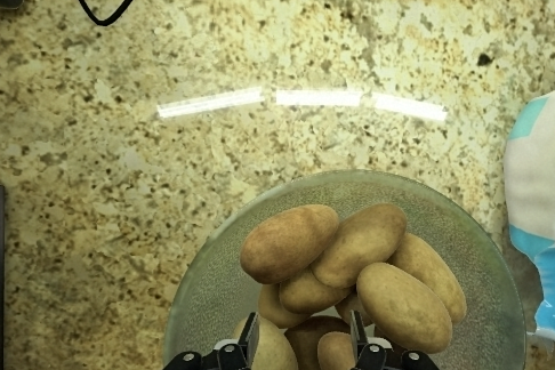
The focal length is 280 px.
Where does the potato at (x=350, y=242) sit, left or right, with respect to the gripper?
Right
Fingertips to the long potato at (x=288, y=252): how far? Say it as you would aloud.
Fifty millimetres
Which vertical way does the arm shift, in its camera's picture, to aim straight at the potato at (x=350, y=242)?
Up
Before approaching the spot at (x=321, y=281), how far must I move horizontally and vertically to be lined up? Say it as you would aloud.
Right twelve millimetres, then up nine millimetres
How much approach distance remains between the fingertips and the potato at (x=350, y=242)? Say it as you would aloud.
Forty-three millimetres
Still short of the spot at (x=321, y=281) after the jaws advance 90 millimetres straight ahead?
No
